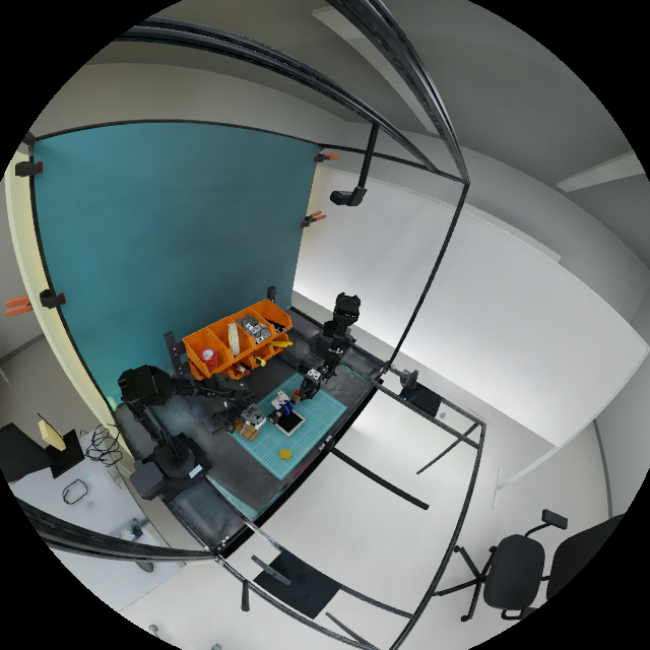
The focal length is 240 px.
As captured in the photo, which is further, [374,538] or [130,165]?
[374,538]

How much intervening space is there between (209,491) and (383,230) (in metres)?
1.44

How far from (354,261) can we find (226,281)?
0.77 meters

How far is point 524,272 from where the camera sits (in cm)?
89.3

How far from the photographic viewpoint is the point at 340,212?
4.453 ft

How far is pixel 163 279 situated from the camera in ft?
2.45

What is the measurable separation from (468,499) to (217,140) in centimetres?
167.5

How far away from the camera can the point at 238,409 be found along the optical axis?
0.70 metres

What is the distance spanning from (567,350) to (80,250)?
6.819 feet

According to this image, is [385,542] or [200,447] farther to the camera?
[385,542]

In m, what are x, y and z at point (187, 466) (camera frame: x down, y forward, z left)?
(0.455, 0.606, 0.442)

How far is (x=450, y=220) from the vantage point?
3.370ft

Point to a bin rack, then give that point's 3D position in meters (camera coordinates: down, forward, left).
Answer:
(183,369), at (0.167, 0.807, 0.535)

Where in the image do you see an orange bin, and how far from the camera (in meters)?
[221, 333], 0.906 meters

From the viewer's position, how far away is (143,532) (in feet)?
1.40

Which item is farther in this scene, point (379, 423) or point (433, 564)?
point (379, 423)

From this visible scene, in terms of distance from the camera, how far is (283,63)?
14.9cm

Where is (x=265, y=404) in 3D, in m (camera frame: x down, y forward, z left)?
(0.336, 0.973, 0.250)

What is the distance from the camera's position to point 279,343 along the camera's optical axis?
104.7 cm
